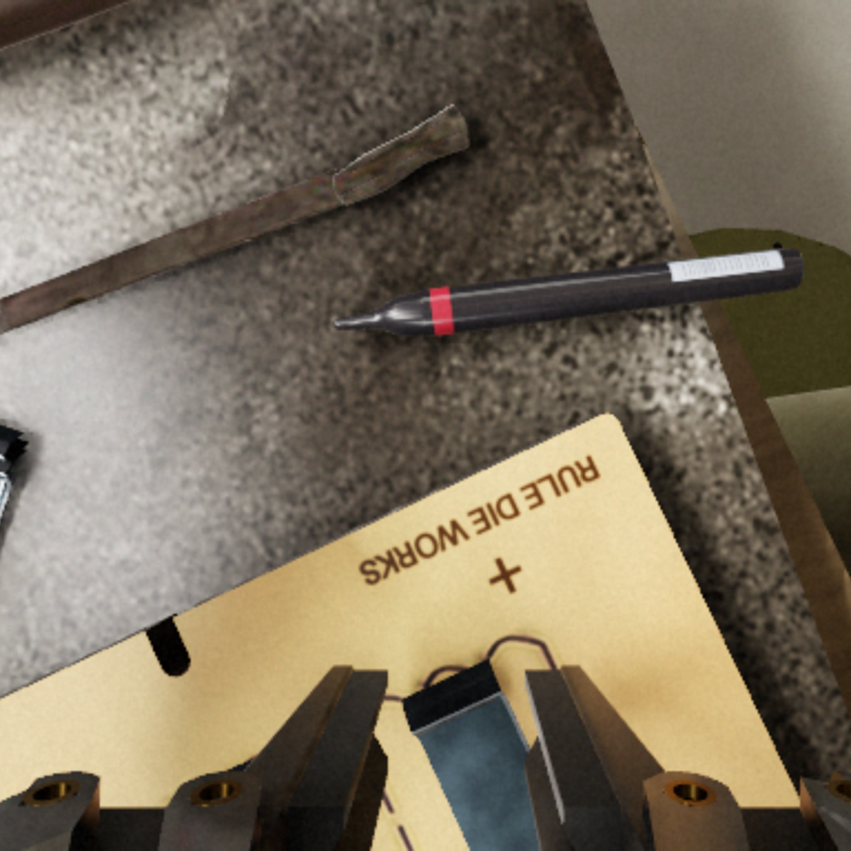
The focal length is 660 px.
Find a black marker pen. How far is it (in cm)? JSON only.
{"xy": [437, 315], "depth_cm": 17.3}
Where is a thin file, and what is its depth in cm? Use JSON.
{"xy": [444, 131], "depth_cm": 17.5}
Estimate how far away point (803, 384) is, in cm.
82.3
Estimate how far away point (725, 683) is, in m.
0.162
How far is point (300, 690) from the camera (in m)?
0.164
